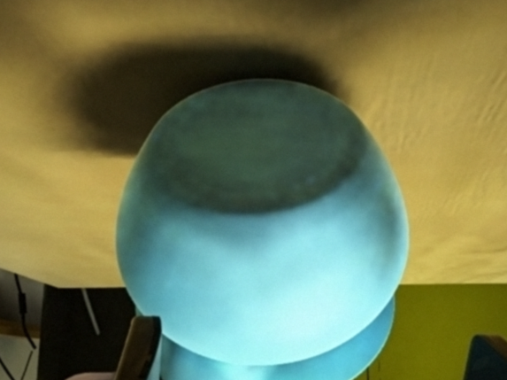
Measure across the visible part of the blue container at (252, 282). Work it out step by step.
True size ≈ 8.9 cm
Edges: (130, 295), (400, 189)
Apparent size = √((400 − 130)² + (295 − 189)²) = 290 px
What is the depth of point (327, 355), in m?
0.197
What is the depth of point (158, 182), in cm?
16.4
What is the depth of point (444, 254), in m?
0.479
